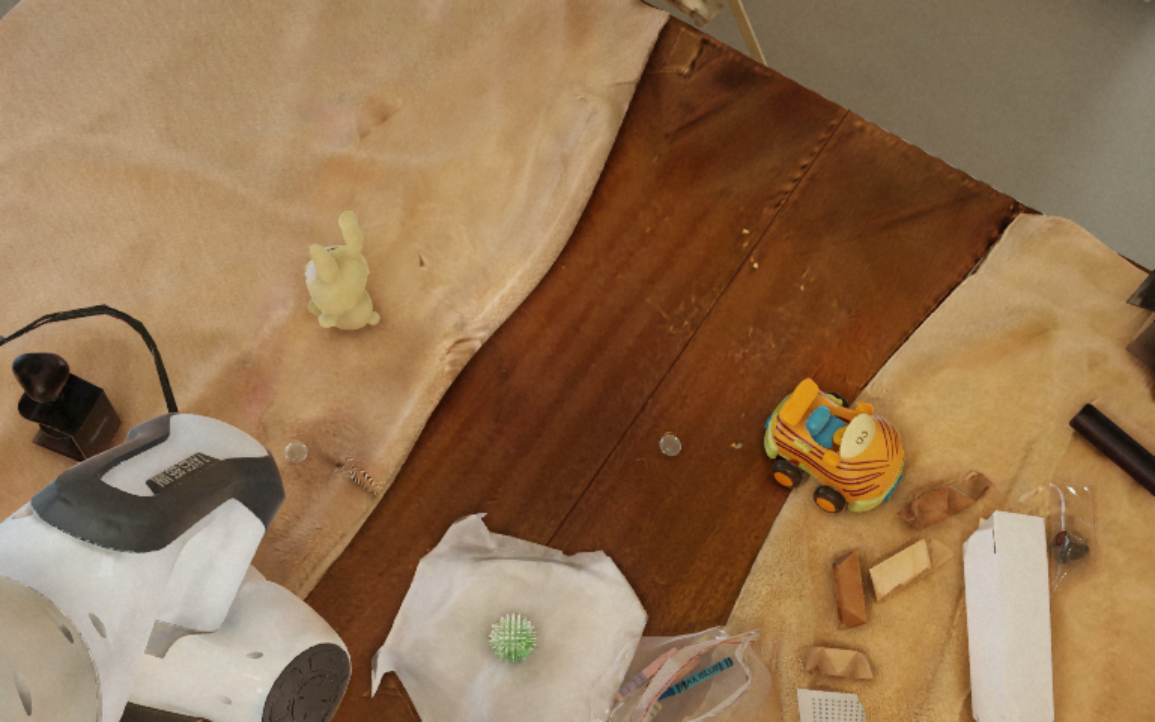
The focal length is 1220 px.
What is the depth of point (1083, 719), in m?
1.01
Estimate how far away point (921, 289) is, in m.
1.21
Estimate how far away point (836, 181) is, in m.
1.26
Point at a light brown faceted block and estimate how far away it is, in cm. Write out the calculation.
Position in the image: (859, 661)
Edge pixels: (806, 658), (868, 666)
Apparent size = √((868 − 806)² + (666 − 658)²) = 63 px
Real size ≈ 5.2 cm
Depth = focal length × real size / apparent size = 1220 × 5.2 / 63 = 100.7 cm
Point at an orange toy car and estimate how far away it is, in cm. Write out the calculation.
Position in the image: (845, 441)
Edge pixels: (773, 412), (896, 486)
Apparent size = √((896 − 773)² + (486 − 412)²) = 144 px
Real size ≈ 12.5 cm
Depth = focal length × real size / apparent size = 1220 × 12.5 / 144 = 105.9 cm
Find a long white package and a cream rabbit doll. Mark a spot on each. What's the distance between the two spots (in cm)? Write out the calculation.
Long white package: pixel (1018, 614), depth ≈ 99.1 cm
Cream rabbit doll: pixel (330, 288), depth ≈ 104.9 cm
Difference across the image ≈ 63.0 cm
Depth difference = 104.9 − 99.1 = 5.8 cm
Distance = √(difference across the image² + depth difference²) = √(63.0² + 5.8²) = 63.3 cm
